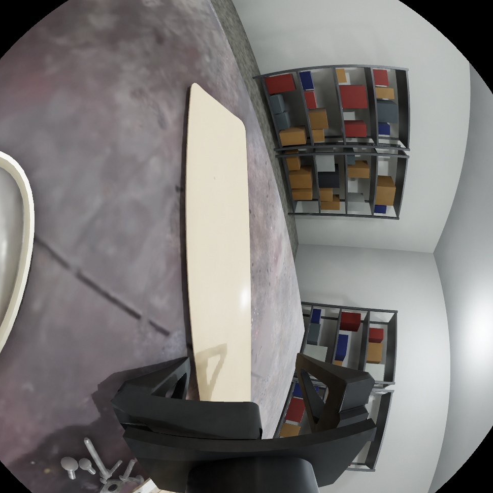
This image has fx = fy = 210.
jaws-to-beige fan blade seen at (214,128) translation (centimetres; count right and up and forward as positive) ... -2.5, 20.0, 4.0
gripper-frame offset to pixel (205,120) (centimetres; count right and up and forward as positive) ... -3.2, 20.2, 2.7
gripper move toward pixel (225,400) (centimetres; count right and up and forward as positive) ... -1.7, -9.5, 4.4
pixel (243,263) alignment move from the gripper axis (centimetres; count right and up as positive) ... 0.4, 6.7
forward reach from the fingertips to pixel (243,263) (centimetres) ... 8.6
